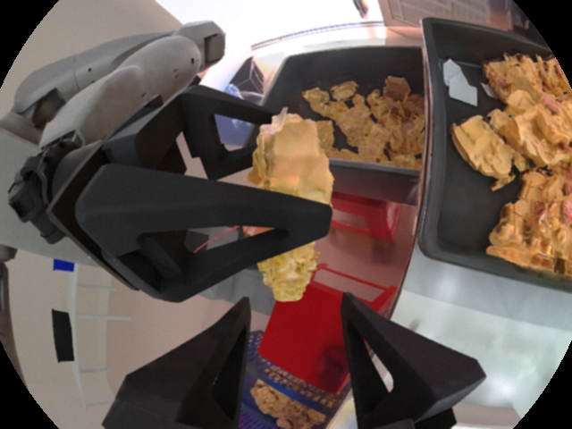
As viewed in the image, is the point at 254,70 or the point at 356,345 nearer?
the point at 356,345

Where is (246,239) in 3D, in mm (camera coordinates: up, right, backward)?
(-10, -15, -81)

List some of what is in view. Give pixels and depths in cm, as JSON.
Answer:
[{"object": "golden-orange lumpy chunk", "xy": [516, 133], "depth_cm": 14.2}, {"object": "red stool", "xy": [376, 215], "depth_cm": 67.0}]

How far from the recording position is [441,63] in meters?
0.265

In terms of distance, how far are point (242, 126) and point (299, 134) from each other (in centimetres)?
126.6

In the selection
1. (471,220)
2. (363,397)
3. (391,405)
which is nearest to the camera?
(391,405)

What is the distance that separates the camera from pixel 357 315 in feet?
0.257

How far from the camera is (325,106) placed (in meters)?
0.669

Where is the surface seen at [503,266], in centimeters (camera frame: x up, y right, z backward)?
(-4.7, 19.7, -11.9)

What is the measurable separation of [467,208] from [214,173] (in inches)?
11.77

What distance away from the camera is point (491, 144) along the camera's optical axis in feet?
0.618

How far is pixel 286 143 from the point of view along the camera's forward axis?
84mm

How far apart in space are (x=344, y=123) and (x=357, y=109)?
64 millimetres

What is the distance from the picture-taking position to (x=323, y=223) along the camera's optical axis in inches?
2.83

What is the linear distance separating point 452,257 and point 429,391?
0.547 ft

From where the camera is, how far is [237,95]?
4.067 feet

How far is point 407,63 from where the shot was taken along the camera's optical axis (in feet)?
1.373

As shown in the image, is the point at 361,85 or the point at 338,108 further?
the point at 338,108
